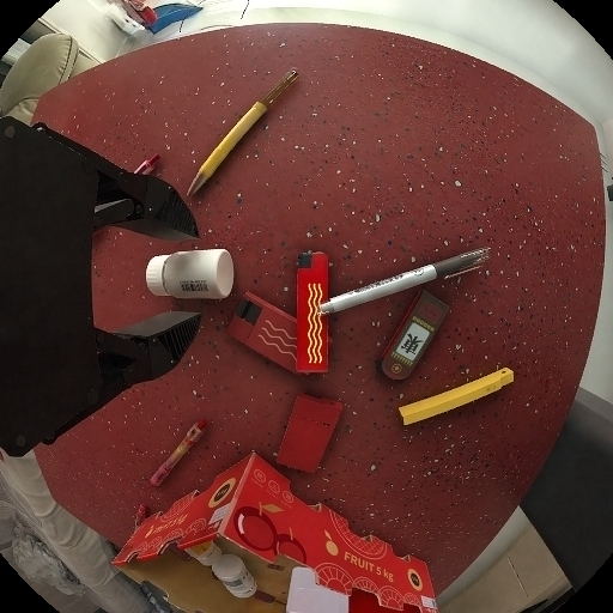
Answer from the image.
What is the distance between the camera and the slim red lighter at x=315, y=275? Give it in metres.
0.176 metres
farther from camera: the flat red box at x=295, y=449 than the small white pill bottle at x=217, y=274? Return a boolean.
true
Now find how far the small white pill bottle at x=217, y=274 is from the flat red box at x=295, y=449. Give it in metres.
0.146 metres
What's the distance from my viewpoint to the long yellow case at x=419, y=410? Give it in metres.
0.181 metres
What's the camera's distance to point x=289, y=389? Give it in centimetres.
20.2 centimetres
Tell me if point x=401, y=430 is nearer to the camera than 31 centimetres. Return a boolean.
true
